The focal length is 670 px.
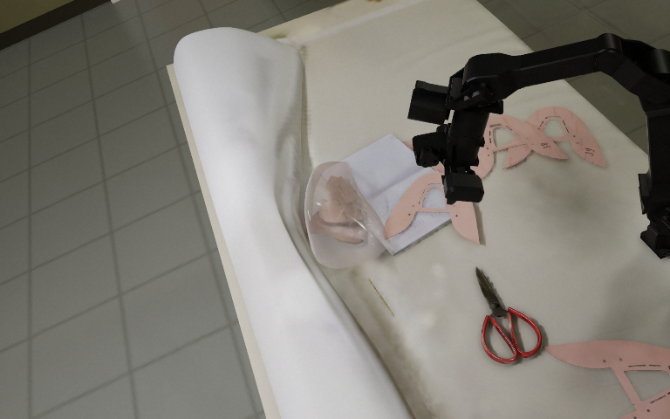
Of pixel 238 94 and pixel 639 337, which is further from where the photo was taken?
pixel 238 94

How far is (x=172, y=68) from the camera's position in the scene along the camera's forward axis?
2019 mm

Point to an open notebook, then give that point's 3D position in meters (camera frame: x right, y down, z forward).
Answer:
(385, 187), at (0.110, -0.049, 1.472)

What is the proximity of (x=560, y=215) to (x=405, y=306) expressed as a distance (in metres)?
0.365

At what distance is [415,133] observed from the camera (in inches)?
62.49

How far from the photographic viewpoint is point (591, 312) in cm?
116.5

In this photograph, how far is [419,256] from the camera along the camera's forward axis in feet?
4.359

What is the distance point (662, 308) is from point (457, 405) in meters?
0.390

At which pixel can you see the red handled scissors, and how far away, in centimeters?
(494, 304), 120.0 centimeters

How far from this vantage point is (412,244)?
4.429ft

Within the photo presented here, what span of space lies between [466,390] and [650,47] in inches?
23.81

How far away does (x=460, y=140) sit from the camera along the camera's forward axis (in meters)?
1.112

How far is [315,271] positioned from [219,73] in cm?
69.8

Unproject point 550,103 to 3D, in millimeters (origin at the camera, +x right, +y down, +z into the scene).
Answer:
(501, -246, 1563)

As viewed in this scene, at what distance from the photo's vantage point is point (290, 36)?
6.594 feet

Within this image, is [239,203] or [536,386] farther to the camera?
[239,203]

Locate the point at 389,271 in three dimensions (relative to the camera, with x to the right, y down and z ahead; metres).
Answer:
(0.107, 0.122, 1.317)

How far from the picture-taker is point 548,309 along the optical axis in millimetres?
1187

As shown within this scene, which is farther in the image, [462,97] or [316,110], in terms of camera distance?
[316,110]
